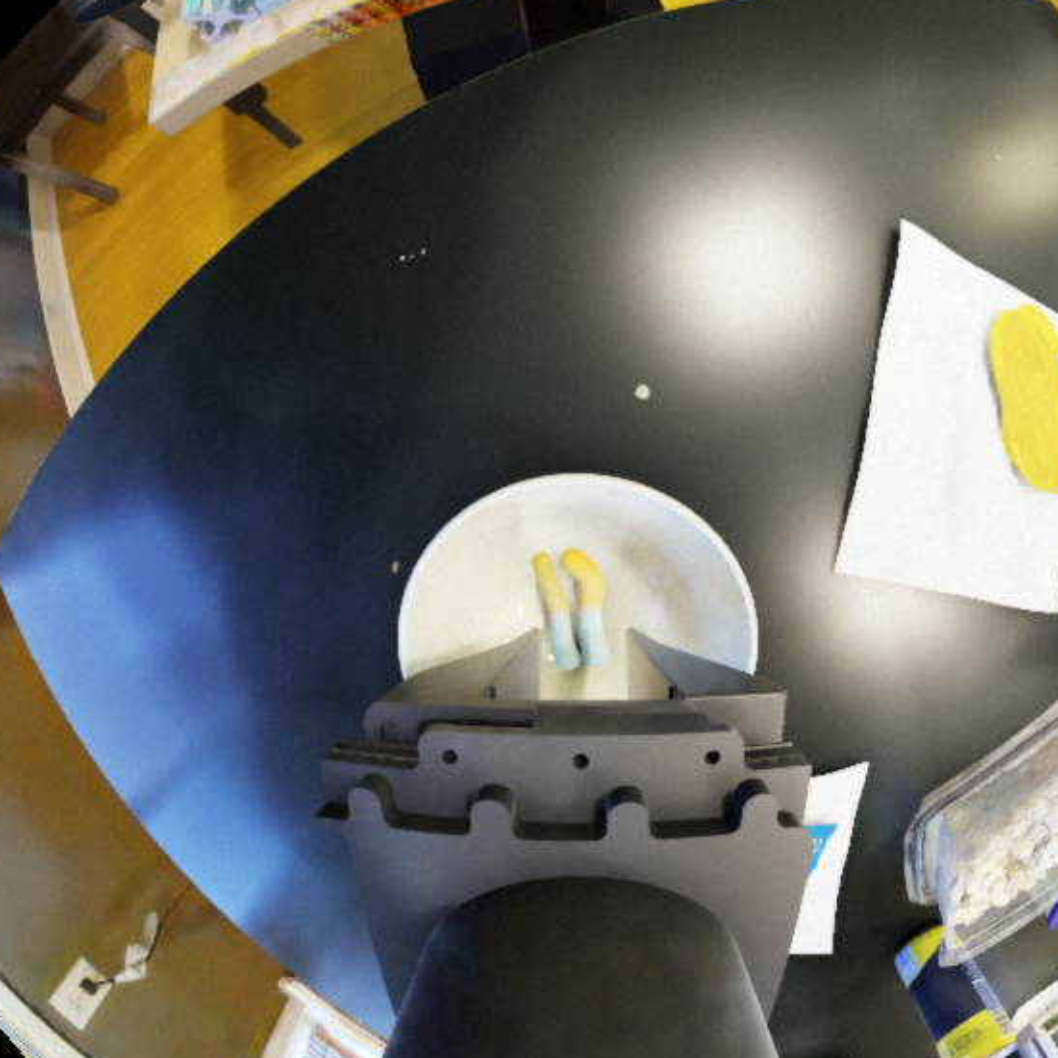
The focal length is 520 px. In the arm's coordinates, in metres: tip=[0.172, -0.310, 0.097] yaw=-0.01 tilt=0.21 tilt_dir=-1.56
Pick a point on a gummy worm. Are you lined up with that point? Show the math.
Gummy worm: at (556, 606)
Where the gripper would land: (584, 608)
Offset right in the picture: about -0.011 m
Offset up in the picture: about 0.002 m
Picture right, in the arm's axes = (cos(yaw), sin(yaw)) = (cos(-0.01), sin(-0.01)) = (1.000, -0.010)
Picture up, in the arm's axes = (-sin(yaw), cos(yaw)) = (0.010, 1.000)
Move = offset right * picture right + offset up * picture up = -0.011 * (1.000, -0.010) + 0.002 * (0.010, 1.000) = (-0.011, 0.002) m
New position = tip + move = (0.172, -0.310) + (-0.011, 0.002) = (0.161, -0.308) m
Distance to move = sqrt((-0.011)^2 + 0.002^2) = 0.011 m
Lined up (within 0.02 m)? 0.011 < 0.02, so yes
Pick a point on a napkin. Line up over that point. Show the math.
Napkin: at (939, 443)
Where the gripper would land: (584, 608)
Offset right in the picture: about 0.166 m
Offset up in the picture: about 0.072 m
Picture right, in the arm's axes = (cos(yaw), sin(yaw)) = (cos(-0.01), sin(-0.01)) = (1.000, -0.010)
Picture up, in the arm's axes = (-sin(yaw), cos(yaw)) = (0.010, 1.000)
Move = offset right * picture right + offset up * picture up = 0.166 * (1.000, -0.010) + 0.072 * (0.010, 1.000) = (0.167, 0.070) m
New position = tip + move = (0.172, -0.310) + (0.167, 0.070) = (0.339, -0.240) m
Distance to move = sqrt(0.167^2 + 0.070^2) = 0.181 m
Lined up before moving (within 0.02 m)? 0.181 >= 0.02, so no
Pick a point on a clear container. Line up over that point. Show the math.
Clear container: at (926, 824)
Where the gripper would land: (584, 608)
Offset right in the picture: about 0.213 m
Offset up in the picture: about -0.154 m
Picture right, in the arm's axes = (cos(yaw), sin(yaw)) = (cos(-0.01), sin(-0.01)) = (1.000, -0.010)
Picture up, in the arm's axes = (-sin(yaw), cos(yaw)) = (0.010, 1.000)
Move = offset right * picture right + offset up * picture up = 0.213 * (1.000, -0.010) + (-0.154) * (0.010, 1.000) = (0.211, -0.156) m
New position = tip + move = (0.172, -0.310) + (0.211, -0.156) = (0.383, -0.466) m
Distance to move = sqrt(0.211^2 + (-0.156)^2) = 0.262 m
Lined up before moving (within 0.02 m)? 0.262 >= 0.02, so no
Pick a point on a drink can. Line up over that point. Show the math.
Drink can: at (962, 999)
Where the gripper would land: (584, 608)
Offset right in the picture: about 0.270 m
Offset up in the picture: about -0.291 m
Picture right, in the arm's axes = (cos(yaw), sin(yaw)) = (cos(-0.01), sin(-0.01)) = (1.000, -0.010)
Picture up, in the arm's axes = (-sin(yaw), cos(yaw)) = (0.010, 1.000)
Move = offset right * picture right + offset up * picture up = 0.270 * (1.000, -0.010) + (-0.291) * (0.010, 1.000) = (0.267, -0.294) m
New position = tip + move = (0.172, -0.310) + (0.267, -0.294) = (0.439, -0.604) m
Distance to move = sqrt(0.267^2 + (-0.294)^2) = 0.397 m
Lined up before moving (within 0.02 m)? 0.397 >= 0.02, so no
